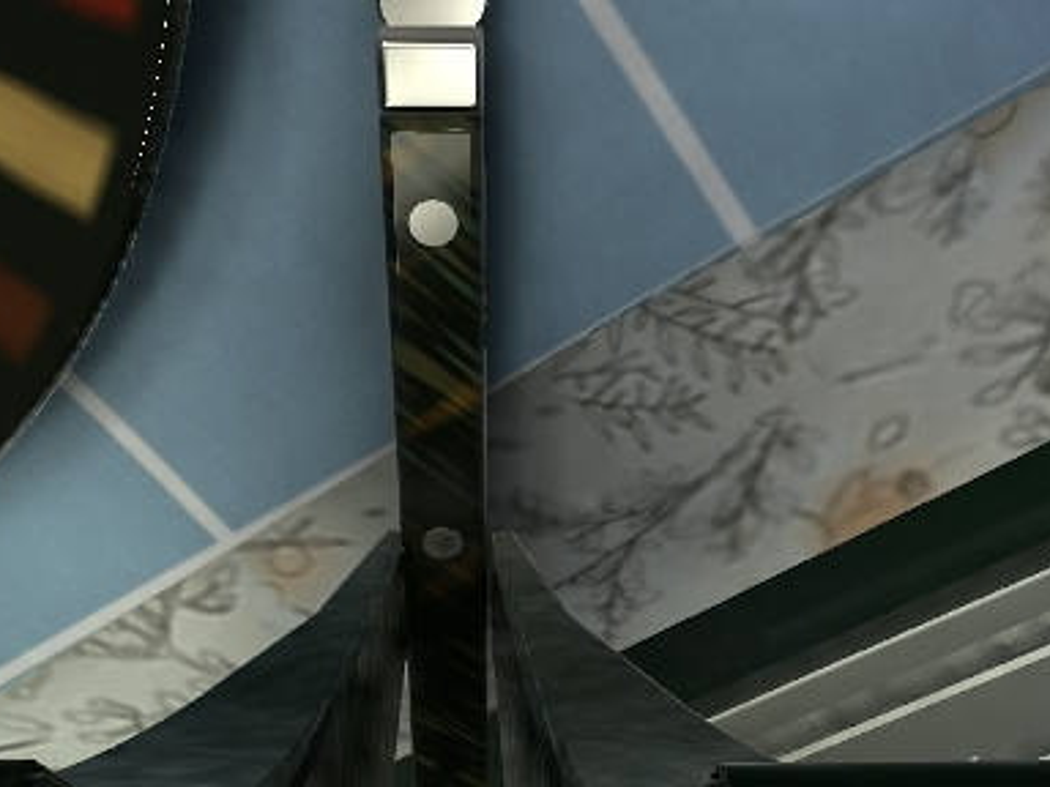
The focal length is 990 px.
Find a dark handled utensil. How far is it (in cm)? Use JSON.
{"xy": [452, 583], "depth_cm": 13.7}
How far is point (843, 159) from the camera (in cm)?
11.6
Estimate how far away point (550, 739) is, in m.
0.08
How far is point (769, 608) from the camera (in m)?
0.18
